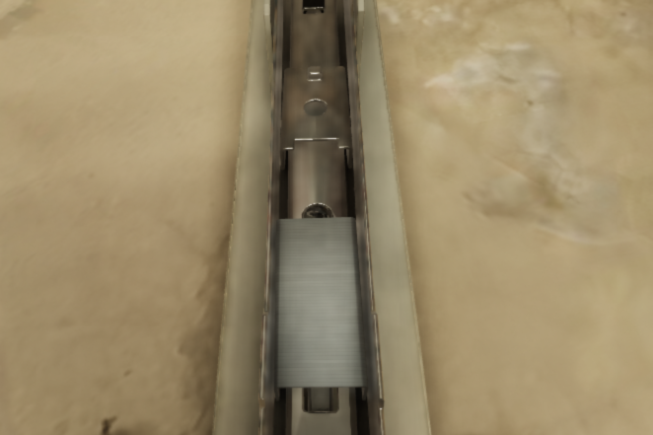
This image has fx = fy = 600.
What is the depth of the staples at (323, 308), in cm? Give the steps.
Physical span: about 1.3 cm
Opposite edges: (275, 308), (362, 308)
Span in pixels = 362 - 275 = 87 px
Distance from the camera = focal length * physical span / span in pixels = 600 * 1.3 / 87 = 9.0 cm
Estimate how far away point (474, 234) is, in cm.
12.4
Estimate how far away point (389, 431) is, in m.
0.097
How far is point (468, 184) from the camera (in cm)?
13.0
